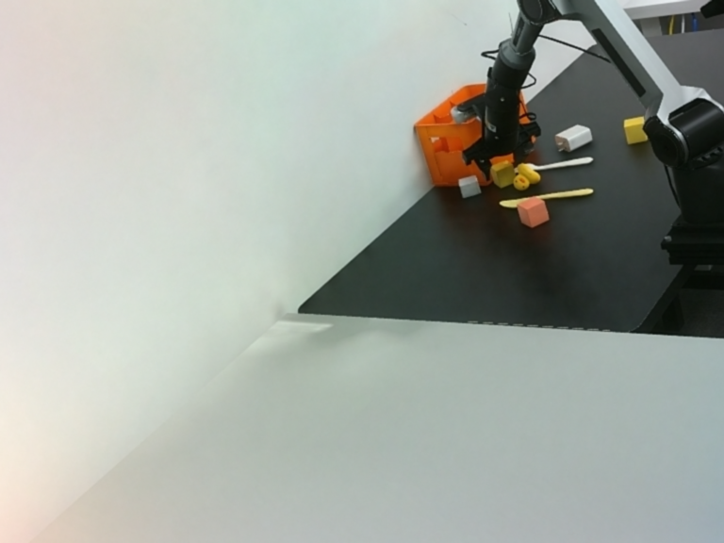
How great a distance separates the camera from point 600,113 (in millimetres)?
2248

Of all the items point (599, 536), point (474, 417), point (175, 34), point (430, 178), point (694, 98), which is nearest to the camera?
point (599, 536)

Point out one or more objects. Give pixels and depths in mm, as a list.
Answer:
- white charger plug (580, 135): 2111 mm

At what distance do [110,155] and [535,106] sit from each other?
1.110 metres

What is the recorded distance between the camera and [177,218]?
65.84 inches

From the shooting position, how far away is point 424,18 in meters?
2.142

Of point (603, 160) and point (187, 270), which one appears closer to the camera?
point (187, 270)

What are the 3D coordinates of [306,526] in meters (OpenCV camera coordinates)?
(-0.064, 0.296, 1.326)

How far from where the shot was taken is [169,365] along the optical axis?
5.468 feet

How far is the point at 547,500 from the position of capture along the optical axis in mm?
1237

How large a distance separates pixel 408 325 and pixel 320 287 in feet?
0.908

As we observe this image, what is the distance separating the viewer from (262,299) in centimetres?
181.7

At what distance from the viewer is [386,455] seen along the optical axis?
1405 mm

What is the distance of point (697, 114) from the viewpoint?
151.9 centimetres

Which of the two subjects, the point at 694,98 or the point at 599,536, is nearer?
the point at 599,536

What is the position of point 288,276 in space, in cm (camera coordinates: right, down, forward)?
(-11.9, 0.8, 186.5)

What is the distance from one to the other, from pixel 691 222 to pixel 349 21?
72.0cm

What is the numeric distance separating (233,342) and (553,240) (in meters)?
0.530
